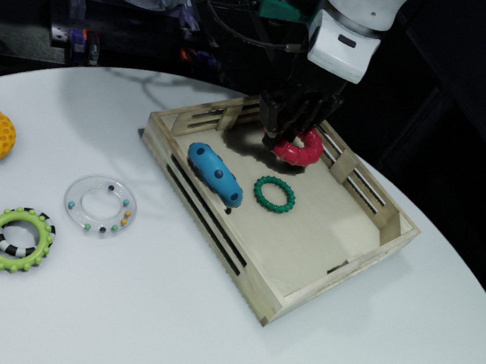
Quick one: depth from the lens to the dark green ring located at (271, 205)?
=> 0.689 m.
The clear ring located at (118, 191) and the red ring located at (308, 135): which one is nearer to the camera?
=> The clear ring.
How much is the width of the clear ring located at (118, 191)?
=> 0.082 m.
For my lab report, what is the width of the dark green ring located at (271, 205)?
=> 0.062 m.
